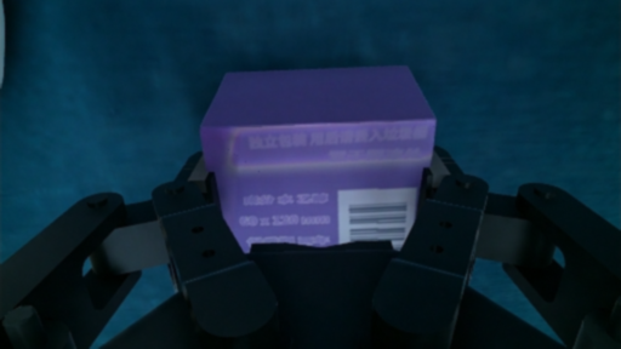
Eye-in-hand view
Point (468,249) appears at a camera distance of 77mm.
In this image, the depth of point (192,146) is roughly 174mm.
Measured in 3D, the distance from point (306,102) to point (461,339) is 81mm.
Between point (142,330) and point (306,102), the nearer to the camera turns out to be point (142,330).
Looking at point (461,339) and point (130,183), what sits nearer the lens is point (461,339).
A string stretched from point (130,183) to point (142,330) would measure 128mm.
